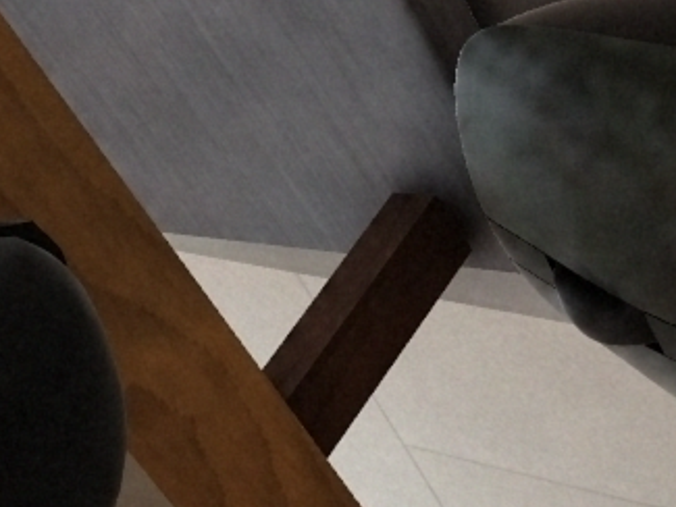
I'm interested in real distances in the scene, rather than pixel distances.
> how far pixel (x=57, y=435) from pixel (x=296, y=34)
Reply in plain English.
The distance is about 14.7 cm.
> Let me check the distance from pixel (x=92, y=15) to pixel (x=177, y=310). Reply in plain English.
That's roughly 9.1 cm.
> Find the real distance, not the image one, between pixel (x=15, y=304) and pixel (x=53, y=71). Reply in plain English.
~19.1 cm
